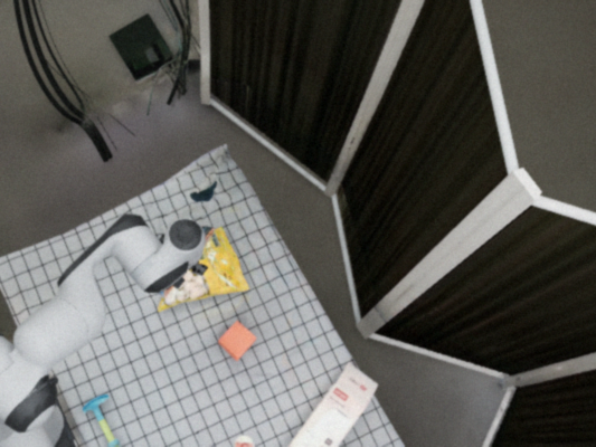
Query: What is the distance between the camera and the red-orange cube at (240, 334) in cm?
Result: The range from the camera to the red-orange cube at (240, 334) is 238 cm.
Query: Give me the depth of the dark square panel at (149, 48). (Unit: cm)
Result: From the viewpoint of this photo, the dark square panel at (149, 48) is 329 cm away.
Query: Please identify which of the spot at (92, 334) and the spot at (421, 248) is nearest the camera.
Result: Weighing the spot at (92, 334) against the spot at (421, 248) for camera distance, the nearer is the spot at (92, 334).
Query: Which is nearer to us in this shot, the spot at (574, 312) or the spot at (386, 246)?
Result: Of the spot at (574, 312) and the spot at (386, 246), the lower depth value goes to the spot at (574, 312).
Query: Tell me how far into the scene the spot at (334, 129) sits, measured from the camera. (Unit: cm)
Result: The estimated depth of the spot at (334, 129) from the camera is 270 cm.
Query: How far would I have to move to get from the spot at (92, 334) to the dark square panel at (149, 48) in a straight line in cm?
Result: Going straight from the spot at (92, 334) to the dark square panel at (149, 48) covers 174 cm.
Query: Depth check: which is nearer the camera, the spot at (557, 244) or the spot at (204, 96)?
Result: When the spot at (557, 244) and the spot at (204, 96) are compared by distance to the camera, the closer is the spot at (557, 244).
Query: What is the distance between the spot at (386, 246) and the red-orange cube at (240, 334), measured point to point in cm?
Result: The segment joining the spot at (386, 246) and the red-orange cube at (240, 334) has a length of 46 cm.
